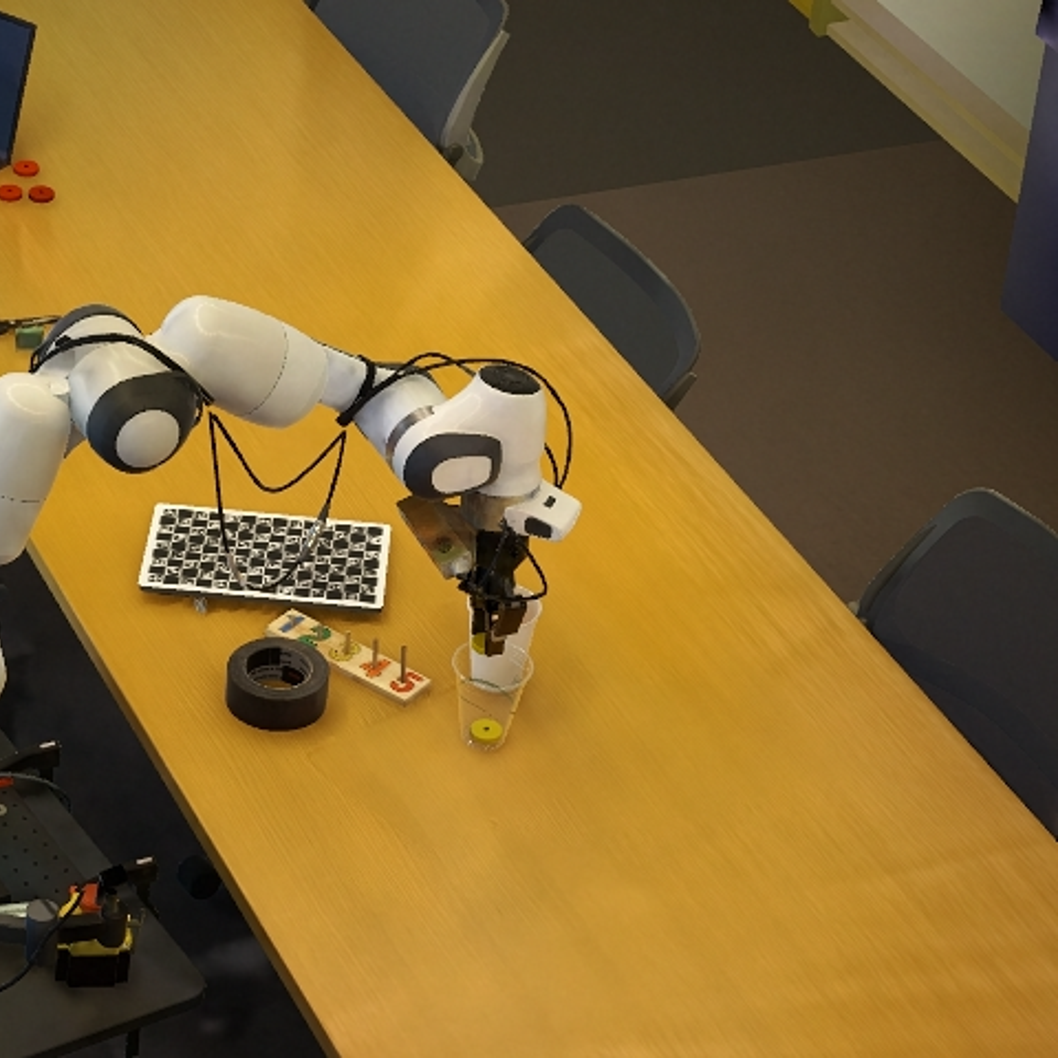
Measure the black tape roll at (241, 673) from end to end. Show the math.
Physical size ≈ 12.1 cm
Edge pixels: (224, 684), (328, 684)
Size in pixels = 328 - 224 = 104 px
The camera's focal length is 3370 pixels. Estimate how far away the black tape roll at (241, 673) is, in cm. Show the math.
Depth = focal length · physical size / size in pixels = 3370 · 12.1 / 104 = 392.1 cm
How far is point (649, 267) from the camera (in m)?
4.792
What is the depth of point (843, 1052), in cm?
354.2
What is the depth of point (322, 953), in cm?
361.4
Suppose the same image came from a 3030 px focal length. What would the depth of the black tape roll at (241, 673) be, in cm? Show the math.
Depth = focal length · physical size / size in pixels = 3030 · 12.1 / 104 = 352.5 cm
